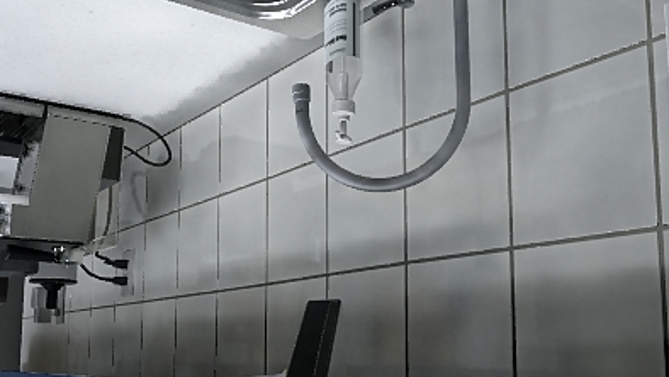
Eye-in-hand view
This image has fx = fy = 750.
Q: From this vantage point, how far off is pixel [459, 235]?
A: ~99.0 cm
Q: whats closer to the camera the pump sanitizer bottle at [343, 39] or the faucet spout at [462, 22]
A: the faucet spout
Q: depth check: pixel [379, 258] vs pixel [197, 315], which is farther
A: pixel [197, 315]
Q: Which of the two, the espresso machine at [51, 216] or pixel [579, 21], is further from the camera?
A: the espresso machine at [51, 216]
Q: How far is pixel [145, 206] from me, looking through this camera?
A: ~194.1 cm
